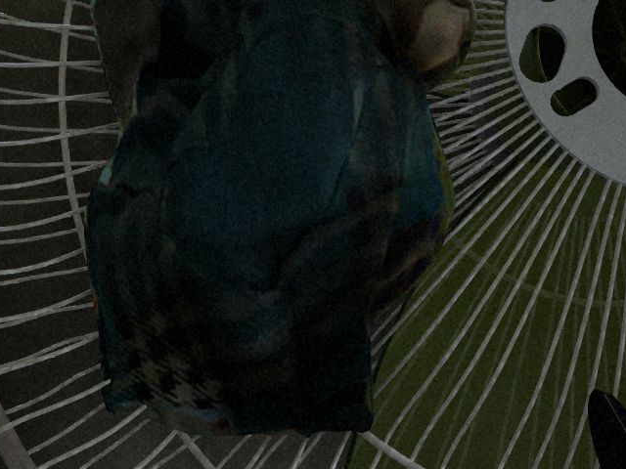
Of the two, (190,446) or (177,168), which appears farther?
(190,446)

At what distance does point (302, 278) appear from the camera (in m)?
0.170

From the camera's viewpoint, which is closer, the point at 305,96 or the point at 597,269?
the point at 305,96

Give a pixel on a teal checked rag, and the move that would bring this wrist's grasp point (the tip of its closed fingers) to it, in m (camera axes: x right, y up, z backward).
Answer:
[263, 169], offset (-0.007, 0.035, -0.062)

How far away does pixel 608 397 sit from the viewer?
9.7 cm

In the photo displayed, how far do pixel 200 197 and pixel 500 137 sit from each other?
0.123m

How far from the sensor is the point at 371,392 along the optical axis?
0.610ft

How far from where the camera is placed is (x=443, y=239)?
18.0 cm

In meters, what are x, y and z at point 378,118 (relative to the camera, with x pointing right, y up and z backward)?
(0.016, 0.029, -0.178)

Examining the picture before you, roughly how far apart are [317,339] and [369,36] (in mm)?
78

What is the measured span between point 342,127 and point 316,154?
0.40 inches

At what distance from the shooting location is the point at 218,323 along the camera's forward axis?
0.171 metres

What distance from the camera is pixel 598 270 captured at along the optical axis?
19.4cm

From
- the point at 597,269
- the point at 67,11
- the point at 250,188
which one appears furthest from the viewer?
the point at 67,11

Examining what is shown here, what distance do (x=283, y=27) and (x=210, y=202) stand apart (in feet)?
0.161

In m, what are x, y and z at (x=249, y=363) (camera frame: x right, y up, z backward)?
(-0.015, -0.031, -0.171)

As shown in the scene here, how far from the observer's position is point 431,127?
18.4cm

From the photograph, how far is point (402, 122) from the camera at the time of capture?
18.1 centimetres
